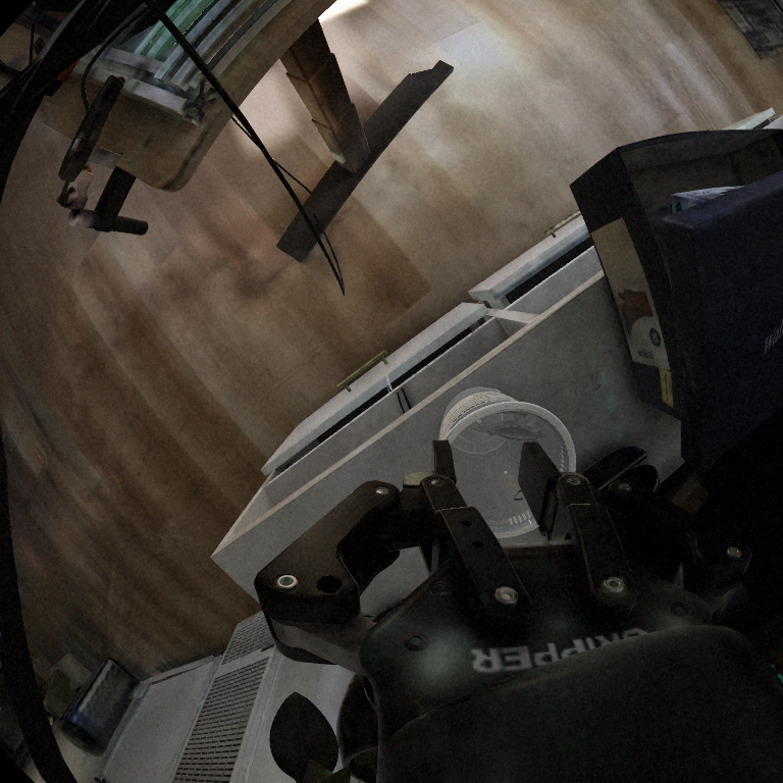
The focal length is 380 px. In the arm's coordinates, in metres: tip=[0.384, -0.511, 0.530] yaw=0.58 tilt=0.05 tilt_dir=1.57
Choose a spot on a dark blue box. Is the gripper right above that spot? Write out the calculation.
Dark blue box: pixel (759, 306)
Where the gripper would land: (429, 343)
Gap right in the image ≈ 0.261 m
Gap up in the image ≈ 0.096 m
Image right, in the arm's axes = (cos(yaw), sin(yaw)) = (cos(0.58), sin(0.58)) = (0.836, 0.548)
Image up, in the arm's axes = (-sin(yaw), cos(yaw)) = (-0.548, 0.836)
Move = gap right × image right + gap up × image up = 0.261 × (0.836, 0.548) + 0.096 × (-0.548, 0.836) = (0.166, 0.223) m
New position = tip + move = (0.384, -0.511) + (0.166, 0.223) = (0.550, -0.288) m
Length of the move = √(0.166² + 0.223²) = 0.278 m
Lined up (within 0.02 m)? 0.278 ≥ 0.02, so no
